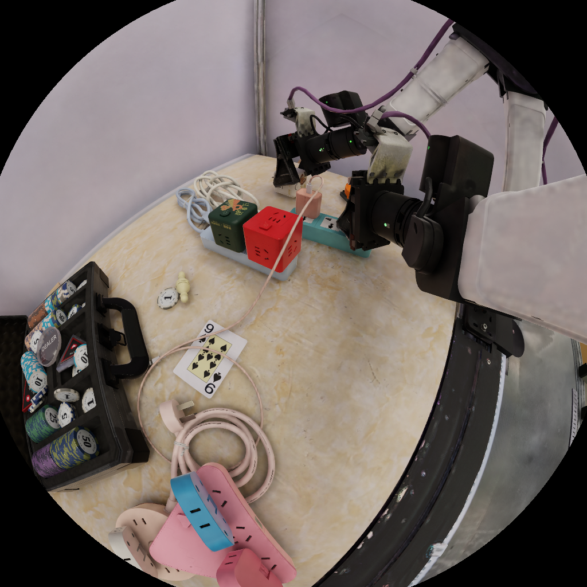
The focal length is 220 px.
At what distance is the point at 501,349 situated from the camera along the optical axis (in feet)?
0.787

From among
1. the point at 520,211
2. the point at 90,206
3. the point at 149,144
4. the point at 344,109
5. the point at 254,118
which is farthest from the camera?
the point at 254,118

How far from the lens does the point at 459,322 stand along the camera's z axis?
0.926 feet

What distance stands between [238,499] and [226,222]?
315mm

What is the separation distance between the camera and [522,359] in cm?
23.7

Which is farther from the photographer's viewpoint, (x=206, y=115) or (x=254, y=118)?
(x=254, y=118)

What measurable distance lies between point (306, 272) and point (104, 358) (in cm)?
31.2

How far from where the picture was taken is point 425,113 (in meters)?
0.184

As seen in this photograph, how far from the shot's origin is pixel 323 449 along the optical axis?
0.626 ft

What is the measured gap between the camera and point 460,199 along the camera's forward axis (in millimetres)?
86

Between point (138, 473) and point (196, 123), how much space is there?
77.1 cm

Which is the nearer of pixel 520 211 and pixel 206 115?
pixel 520 211

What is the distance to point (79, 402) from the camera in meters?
0.157

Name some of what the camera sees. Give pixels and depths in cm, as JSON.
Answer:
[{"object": "blue plug", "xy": [197, 493], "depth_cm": 8.8}, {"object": "thin pink charging cable", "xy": [152, 362], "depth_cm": 23.2}, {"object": "playing card", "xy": [207, 378], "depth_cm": 23.2}, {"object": "round dealer disc", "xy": [53, 341], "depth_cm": 17.0}, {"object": "poker chip roll", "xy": [88, 431], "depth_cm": 13.2}]

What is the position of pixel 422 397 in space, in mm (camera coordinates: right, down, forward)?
(163, 131, 220)

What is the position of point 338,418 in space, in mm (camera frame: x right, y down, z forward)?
(50, 139, 211)

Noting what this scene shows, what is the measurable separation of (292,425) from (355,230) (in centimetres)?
23.6

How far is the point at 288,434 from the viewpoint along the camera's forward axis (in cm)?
20.1
